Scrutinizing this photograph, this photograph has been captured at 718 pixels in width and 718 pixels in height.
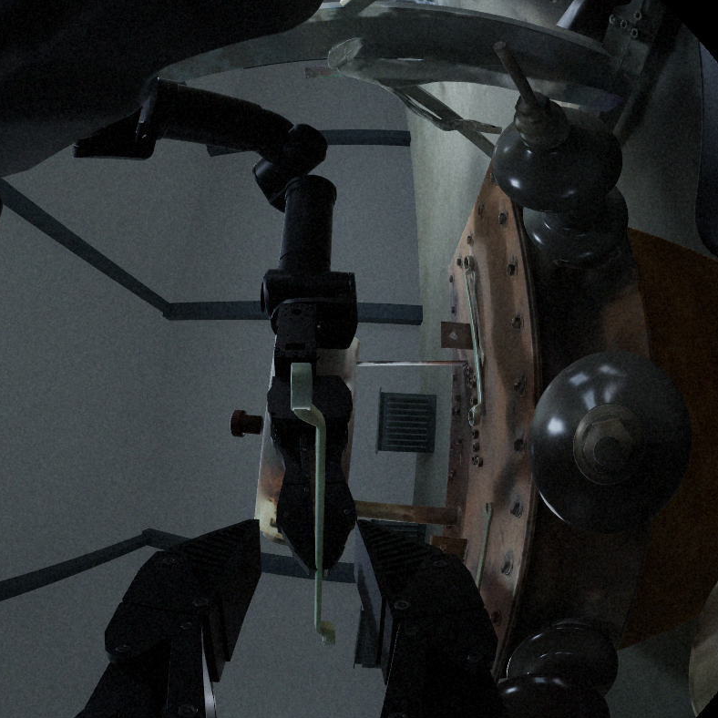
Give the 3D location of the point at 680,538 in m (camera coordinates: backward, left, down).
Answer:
(-0.346, -0.530, 0.268)

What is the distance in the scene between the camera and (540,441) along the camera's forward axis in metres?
0.23

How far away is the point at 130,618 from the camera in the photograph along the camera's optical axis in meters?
0.05

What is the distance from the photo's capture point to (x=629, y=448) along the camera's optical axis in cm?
14.9

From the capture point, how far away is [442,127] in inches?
35.86

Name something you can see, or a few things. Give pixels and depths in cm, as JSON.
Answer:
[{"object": "insulator", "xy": [545, 178], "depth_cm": 24.4}, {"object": "silver double ring wrench", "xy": [474, 422], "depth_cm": 50.3}]

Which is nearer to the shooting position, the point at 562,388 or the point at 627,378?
the point at 627,378

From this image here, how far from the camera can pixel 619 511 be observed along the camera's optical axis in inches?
7.00

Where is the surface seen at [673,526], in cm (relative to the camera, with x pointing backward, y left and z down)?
(-35.1, -50.6, 24.4)

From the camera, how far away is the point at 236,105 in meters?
0.39

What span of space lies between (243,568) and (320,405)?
0.22m

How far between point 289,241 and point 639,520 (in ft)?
1.62

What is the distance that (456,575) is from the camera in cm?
8.7

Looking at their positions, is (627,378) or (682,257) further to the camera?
(682,257)

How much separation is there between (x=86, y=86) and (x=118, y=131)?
0.24 metres

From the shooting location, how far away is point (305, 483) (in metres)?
0.28

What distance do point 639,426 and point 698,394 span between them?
0.47m

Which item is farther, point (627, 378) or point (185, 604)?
point (627, 378)
